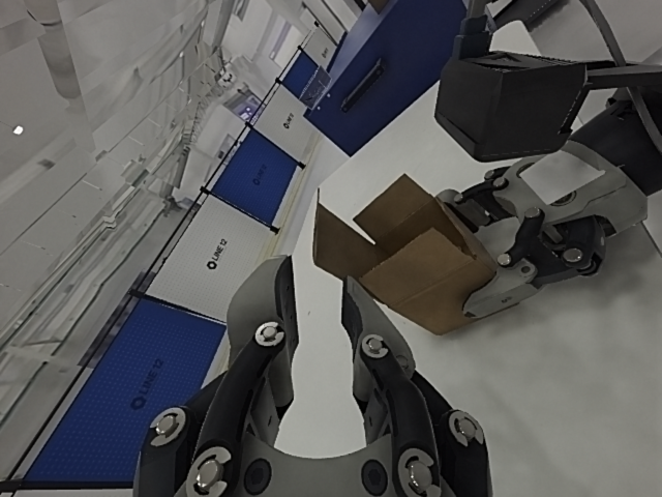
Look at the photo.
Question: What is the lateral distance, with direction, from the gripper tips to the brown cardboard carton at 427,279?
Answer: My estimate is 75 millimetres to the right.

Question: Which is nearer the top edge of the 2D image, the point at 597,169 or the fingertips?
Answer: The point at 597,169 is closer to the top edge than the fingertips.

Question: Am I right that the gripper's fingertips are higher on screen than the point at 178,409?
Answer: Yes.

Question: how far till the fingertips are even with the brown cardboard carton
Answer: About 30 millimetres.

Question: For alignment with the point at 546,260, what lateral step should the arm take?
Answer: It's 150 millimetres to the right.

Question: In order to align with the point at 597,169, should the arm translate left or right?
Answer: Confirmed: right.

